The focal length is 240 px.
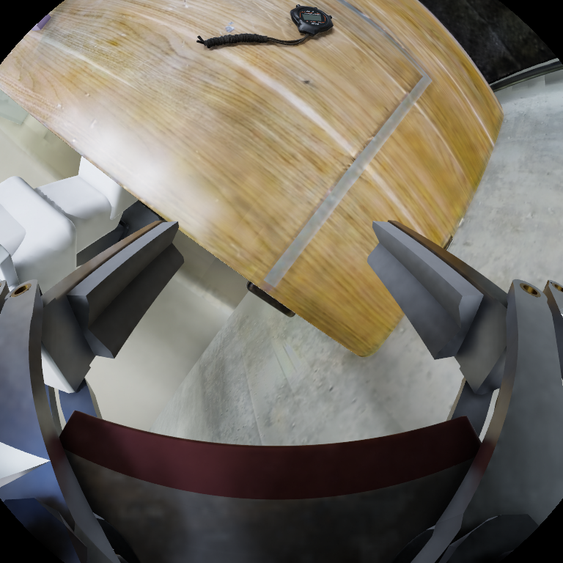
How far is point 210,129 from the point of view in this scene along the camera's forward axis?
0.24 m

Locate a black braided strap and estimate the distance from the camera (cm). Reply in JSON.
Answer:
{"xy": [226, 40], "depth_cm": 20.1}

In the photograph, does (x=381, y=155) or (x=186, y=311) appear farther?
(x=186, y=311)

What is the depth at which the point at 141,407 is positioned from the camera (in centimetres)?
122.5

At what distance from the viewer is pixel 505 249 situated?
0.26 m

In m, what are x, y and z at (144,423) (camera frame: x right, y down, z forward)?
(-0.905, 0.939, 1.256)

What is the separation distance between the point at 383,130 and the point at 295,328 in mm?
502

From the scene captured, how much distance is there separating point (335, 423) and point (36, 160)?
174.4 centimetres

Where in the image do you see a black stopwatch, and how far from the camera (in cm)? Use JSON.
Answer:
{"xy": [303, 16], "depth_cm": 20.2}

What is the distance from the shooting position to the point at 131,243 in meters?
0.07

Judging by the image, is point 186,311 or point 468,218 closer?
point 468,218

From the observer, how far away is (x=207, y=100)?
0.23m

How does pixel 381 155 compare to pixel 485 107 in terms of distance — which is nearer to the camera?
pixel 381 155

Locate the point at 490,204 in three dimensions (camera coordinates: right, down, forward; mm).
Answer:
(377, -139, 314)

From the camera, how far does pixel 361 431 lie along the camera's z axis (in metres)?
0.30

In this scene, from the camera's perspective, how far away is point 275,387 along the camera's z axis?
54.5 centimetres

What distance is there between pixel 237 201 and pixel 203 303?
97.6 centimetres

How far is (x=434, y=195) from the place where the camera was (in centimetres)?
33.4

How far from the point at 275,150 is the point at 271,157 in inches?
0.42
